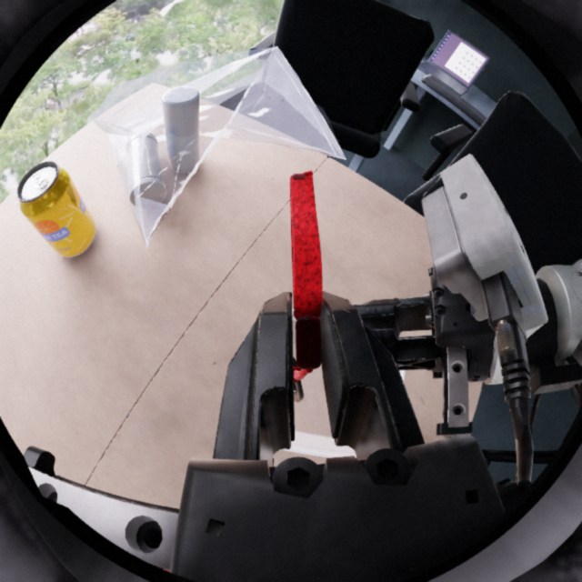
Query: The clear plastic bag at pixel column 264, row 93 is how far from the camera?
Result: Estimated at 355 millimetres.
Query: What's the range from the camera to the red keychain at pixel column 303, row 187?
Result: Around 98 millimetres.
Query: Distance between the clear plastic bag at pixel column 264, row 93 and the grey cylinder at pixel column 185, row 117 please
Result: approx 151 millimetres
